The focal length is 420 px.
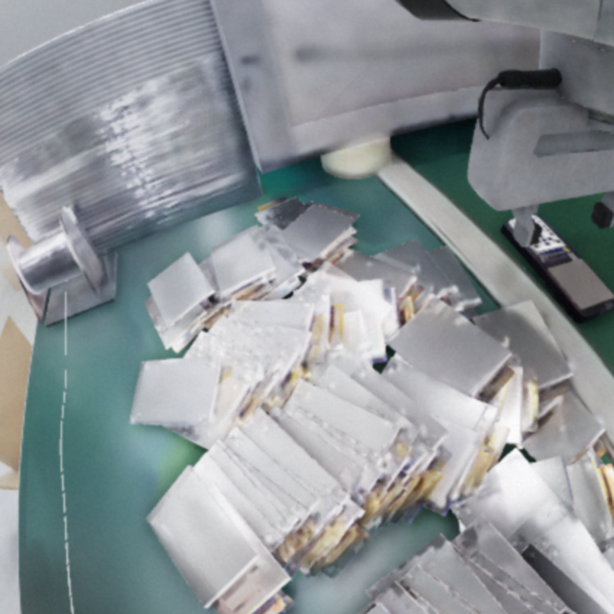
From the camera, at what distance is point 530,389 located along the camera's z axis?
238 millimetres

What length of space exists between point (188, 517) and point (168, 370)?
115 millimetres

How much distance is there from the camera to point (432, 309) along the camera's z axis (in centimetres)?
28.8

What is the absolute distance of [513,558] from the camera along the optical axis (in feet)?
0.536

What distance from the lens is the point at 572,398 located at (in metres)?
0.236

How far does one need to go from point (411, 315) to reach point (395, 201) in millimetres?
167

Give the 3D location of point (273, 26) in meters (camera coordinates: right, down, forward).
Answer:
(-0.024, -0.253, 0.325)

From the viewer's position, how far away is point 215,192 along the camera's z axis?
44.5cm

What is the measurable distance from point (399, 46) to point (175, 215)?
30.2cm

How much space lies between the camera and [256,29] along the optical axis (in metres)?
0.321

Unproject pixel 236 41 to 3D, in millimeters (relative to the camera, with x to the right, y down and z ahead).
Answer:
(-57, -236, 322)

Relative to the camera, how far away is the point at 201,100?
14.57 inches

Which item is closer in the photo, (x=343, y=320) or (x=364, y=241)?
(x=343, y=320)

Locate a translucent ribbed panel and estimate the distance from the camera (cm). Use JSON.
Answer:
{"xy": [130, 84], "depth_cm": 33.5}

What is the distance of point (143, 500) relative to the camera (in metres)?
0.241

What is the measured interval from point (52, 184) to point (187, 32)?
0.202 metres

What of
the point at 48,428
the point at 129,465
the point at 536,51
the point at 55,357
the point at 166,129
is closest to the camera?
the point at 129,465

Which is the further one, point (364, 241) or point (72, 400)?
point (364, 241)
